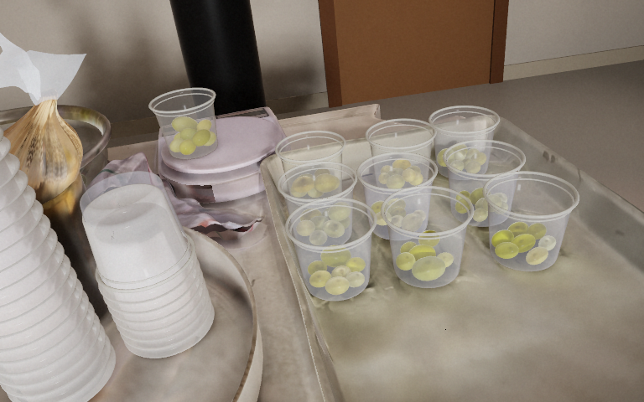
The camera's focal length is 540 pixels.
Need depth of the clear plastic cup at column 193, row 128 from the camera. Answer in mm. 601 mm
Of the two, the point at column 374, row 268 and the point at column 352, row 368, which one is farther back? the point at column 374, row 268
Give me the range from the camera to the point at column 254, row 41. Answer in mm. 1117 mm
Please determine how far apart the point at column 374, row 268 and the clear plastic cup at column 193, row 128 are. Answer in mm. 262 mm
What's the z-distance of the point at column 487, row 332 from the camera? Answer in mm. 408 mm
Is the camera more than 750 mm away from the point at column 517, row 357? no
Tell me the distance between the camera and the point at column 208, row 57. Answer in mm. 1070 mm
